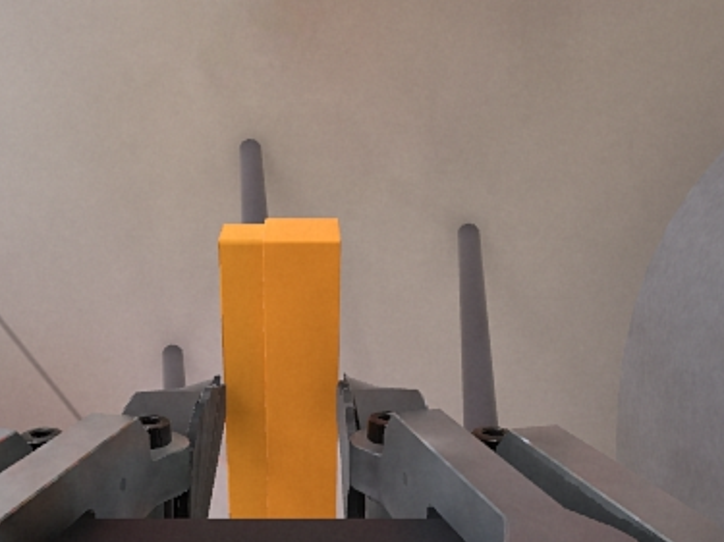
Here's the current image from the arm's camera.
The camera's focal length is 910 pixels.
### Can you estimate how far the orange narrow block near (265, 471) is from the spot at pixel (238, 245)? Measure in inches. Tell me briefly.
2.0 inches or so.

### Can you estimate how far the stool near (473, 317) is from the spot at pixel (711, 413)? Measure in inches. Tell me briefly.
5.0 inches or so.

### Can you estimate how far the spot at pixel (584, 523) is from the spot at pixel (280, 307)? Measure in inches. Tell me briefly.
3.8 inches or so.

### Can you estimate how far the spot at pixel (688, 234) is from the spot at pixel (331, 228)? Measure in inches. Tell me briefly.
16.3 inches or so.

### Looking at this photo, is the orange narrow block near (265, 471) or the stool near (473, 317) farther from where the picture was taken? Tell me briefly.
Looks like the stool.

### Which is more close to camera, the spot at pixel (331, 228) or the spot at pixel (711, 413)? Tell me briefly.
The spot at pixel (331, 228) is closer.

